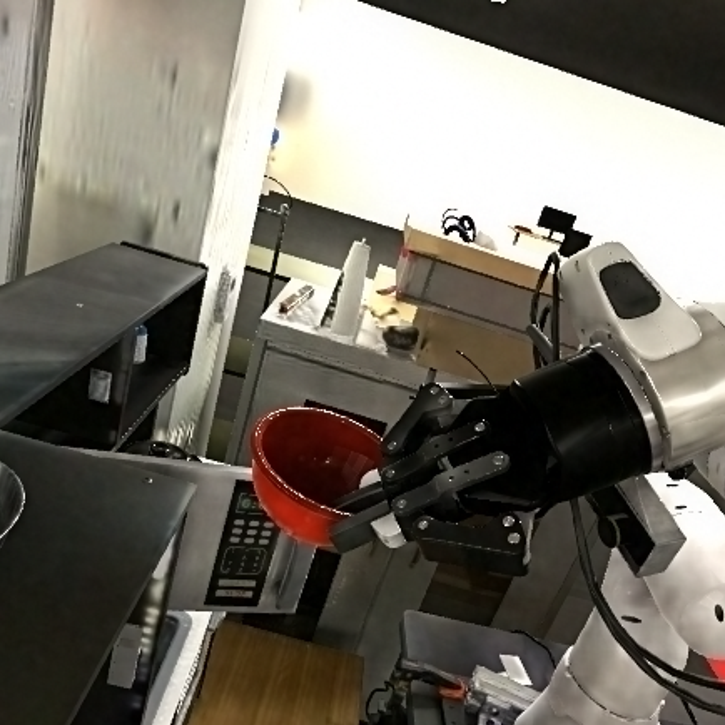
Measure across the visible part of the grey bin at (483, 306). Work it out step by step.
True size ~ 10.7 cm
Edges: (459, 319), (474, 270)
Size in the image = sqrt((474 - 459)**2 + (319 - 270)**2) = 51 px
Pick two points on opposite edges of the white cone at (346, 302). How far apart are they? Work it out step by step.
True size ~ 20.3 cm
Edges: (334, 333), (369, 247)
Size in the image = sqrt((369 - 334)**2 + (333 - 247)**2) = 93 px
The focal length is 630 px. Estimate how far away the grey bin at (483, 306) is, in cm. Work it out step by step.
Distance = focal length * true size / size in the image = 630 * 10.7 / 51 = 132.2 cm
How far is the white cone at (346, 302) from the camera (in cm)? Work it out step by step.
Distance = focal length * true size / size in the image = 630 * 20.3 / 93 = 137.5 cm
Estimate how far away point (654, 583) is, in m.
0.649
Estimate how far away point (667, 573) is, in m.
0.628
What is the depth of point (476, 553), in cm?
31.8
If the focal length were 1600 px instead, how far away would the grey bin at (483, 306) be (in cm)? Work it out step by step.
Distance = focal length * true size / size in the image = 1600 * 10.7 / 51 = 335.7 cm
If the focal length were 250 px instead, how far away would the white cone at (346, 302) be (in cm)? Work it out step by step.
Distance = focal length * true size / size in the image = 250 * 20.3 / 93 = 54.6 cm
